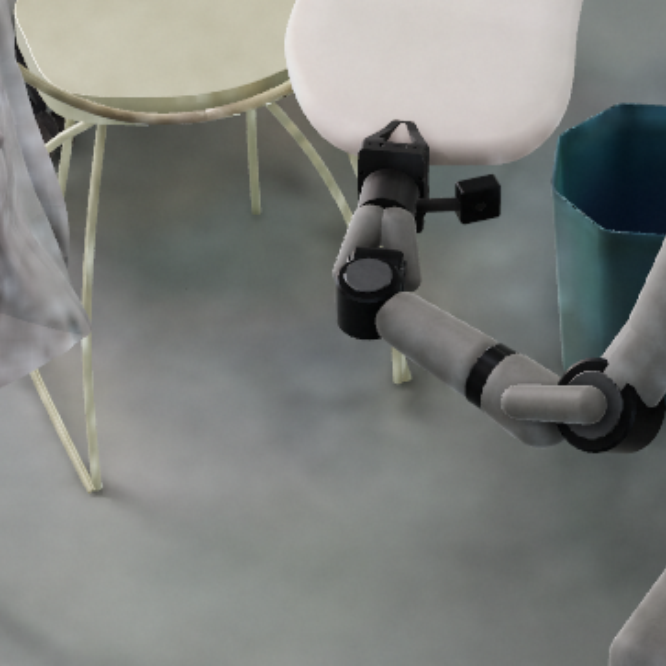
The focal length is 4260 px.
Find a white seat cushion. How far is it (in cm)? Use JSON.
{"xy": [380, 35], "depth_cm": 439.4}
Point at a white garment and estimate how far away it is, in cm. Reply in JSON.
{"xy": [8, 213], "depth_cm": 413.1}
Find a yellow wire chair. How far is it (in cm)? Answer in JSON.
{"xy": [204, 59], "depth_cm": 465.0}
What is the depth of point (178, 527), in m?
4.718
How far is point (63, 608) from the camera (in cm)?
462.3
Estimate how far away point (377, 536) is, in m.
4.706
